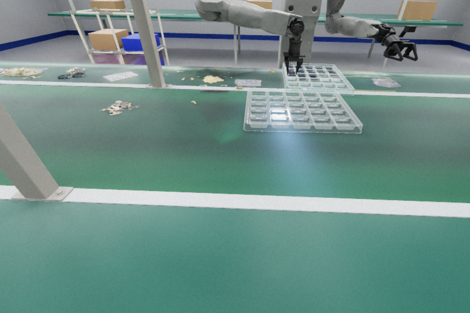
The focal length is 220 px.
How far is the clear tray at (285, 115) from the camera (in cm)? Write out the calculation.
Actual size ≈ 39.3 cm
Opposite edges: (245, 109), (353, 111)
Apparent size = √((353 - 245)² + (111 - 109)²) = 108 px
Depth = focal length · actual size / apparent size = 220 · 39.3 / 108 = 80.1 cm
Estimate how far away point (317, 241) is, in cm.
40.5
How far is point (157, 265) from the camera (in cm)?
36.4
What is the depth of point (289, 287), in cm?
34.2
